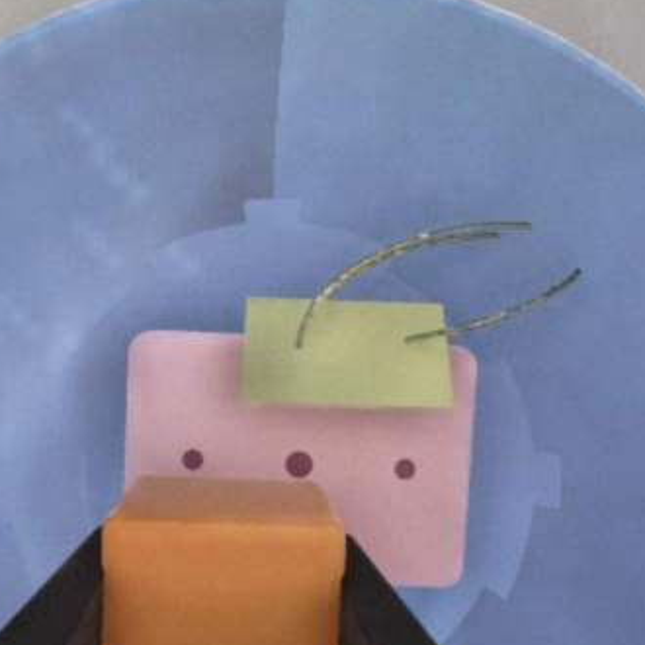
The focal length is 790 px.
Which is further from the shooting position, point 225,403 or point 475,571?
point 475,571

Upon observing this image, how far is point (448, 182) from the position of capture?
0.140 m

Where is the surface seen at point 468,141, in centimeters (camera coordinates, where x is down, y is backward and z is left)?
(-2.8, -13.0, -2.3)

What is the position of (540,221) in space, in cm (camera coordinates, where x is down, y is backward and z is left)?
(-1.7, -13.6, -3.6)

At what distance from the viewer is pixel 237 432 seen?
0.454ft

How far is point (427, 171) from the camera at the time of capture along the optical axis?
140 millimetres

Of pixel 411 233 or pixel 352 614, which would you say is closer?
pixel 352 614

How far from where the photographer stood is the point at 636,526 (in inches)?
5.54

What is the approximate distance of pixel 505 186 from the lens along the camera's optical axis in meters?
0.135

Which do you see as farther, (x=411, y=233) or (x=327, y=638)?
(x=411, y=233)

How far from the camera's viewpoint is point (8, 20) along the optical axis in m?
0.167

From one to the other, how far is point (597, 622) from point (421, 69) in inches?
3.97

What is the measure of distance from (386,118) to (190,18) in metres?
0.037

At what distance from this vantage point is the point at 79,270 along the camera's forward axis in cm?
14.6

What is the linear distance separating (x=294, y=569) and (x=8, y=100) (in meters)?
0.071

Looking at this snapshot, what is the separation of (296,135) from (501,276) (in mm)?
47

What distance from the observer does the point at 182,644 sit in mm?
85
